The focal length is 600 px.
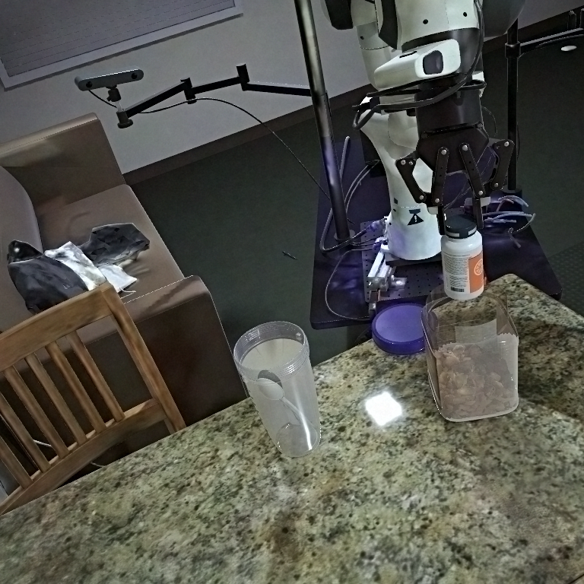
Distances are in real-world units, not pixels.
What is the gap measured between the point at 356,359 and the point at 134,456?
0.389 m

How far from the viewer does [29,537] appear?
0.863m

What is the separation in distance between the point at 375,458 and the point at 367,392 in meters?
0.128

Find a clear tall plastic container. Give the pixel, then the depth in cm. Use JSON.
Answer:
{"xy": [264, 346], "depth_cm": 85.3}

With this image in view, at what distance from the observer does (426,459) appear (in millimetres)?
825

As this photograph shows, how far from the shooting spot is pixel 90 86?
149.9 centimetres

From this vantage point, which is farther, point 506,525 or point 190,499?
point 190,499

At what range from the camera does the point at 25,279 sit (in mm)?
2096

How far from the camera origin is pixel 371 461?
84.2 centimetres

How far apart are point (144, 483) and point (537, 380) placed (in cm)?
60.4

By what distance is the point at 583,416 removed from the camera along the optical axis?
2.715 ft

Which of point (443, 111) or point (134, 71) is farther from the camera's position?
point (134, 71)

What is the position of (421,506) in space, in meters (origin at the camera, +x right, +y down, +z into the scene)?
(0.165, 0.273, 0.770)

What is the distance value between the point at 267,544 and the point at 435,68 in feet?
1.987

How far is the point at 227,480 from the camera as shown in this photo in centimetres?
86.9

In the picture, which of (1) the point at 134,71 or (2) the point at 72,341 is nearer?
(2) the point at 72,341

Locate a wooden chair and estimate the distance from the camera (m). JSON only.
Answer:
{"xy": [18, 336], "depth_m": 1.199}

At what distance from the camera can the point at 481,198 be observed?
72.7 centimetres

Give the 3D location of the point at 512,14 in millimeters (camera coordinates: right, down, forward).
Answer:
(269, -339, 738)
